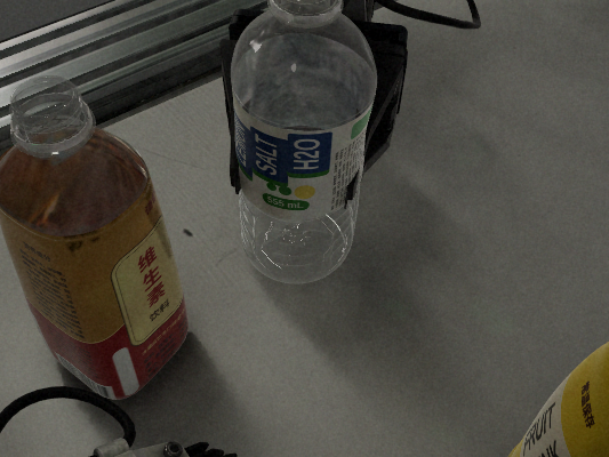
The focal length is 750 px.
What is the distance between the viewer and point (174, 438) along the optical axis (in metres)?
0.397

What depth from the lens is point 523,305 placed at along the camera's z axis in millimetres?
454

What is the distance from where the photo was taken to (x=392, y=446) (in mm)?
396

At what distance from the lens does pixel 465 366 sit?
0.427 m

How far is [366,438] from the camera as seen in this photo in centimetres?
39.9

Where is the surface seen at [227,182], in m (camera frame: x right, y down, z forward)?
(-0.052, -0.031, 0.512)

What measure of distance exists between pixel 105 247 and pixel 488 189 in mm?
290

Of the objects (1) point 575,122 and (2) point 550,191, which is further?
(1) point 575,122

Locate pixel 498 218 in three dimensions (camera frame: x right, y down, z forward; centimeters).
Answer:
(12.9, -0.6, 49.7)

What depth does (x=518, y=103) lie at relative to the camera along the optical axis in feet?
1.872

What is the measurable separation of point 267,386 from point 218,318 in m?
0.054

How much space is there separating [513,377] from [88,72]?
14.54 inches

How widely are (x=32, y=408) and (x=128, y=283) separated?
0.114 m

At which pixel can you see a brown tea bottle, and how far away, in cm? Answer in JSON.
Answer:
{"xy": [110, 287], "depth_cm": 33.6}

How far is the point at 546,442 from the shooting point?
0.906 feet

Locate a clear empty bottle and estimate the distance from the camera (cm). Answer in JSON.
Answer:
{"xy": [285, 55], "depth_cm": 32.8}

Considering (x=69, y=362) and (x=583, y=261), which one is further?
(x=583, y=261)

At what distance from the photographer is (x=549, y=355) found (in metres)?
0.433

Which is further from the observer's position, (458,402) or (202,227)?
(202,227)
